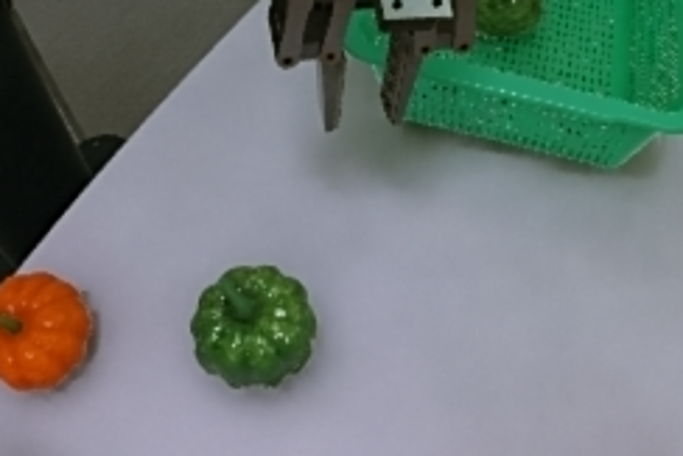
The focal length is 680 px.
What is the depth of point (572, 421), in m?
0.412
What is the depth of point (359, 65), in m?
0.591
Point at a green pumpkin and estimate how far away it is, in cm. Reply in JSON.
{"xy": [253, 348], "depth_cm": 39.8}
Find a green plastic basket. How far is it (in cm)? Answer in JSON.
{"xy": [642, 1], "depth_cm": 58.1}
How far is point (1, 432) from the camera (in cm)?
41.5
